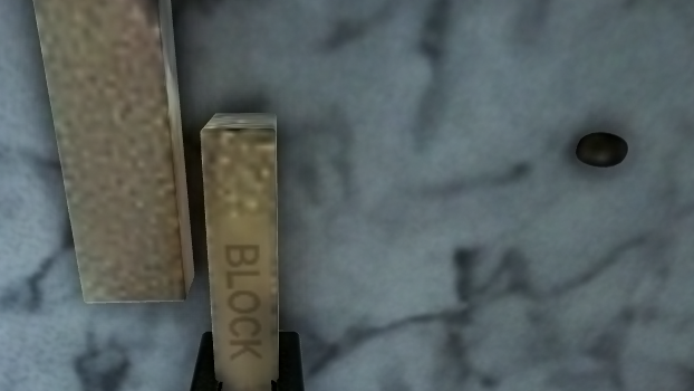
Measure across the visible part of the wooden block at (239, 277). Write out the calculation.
True size: about 1.5 cm
Edge pixels: (208, 278), (277, 277)
Apparent size = sqrt((277 - 208)^2 + (278 - 277)^2) = 69 px
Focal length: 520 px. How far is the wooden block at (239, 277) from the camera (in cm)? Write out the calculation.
Depth = focal length * true size / apparent size = 520 * 1.5 / 69 = 11.3 cm
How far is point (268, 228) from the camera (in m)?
0.107
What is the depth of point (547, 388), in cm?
15.0
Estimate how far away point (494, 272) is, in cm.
13.7
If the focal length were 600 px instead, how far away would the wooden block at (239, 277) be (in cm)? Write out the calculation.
Depth = focal length * true size / apparent size = 600 * 1.5 / 69 = 13.0 cm
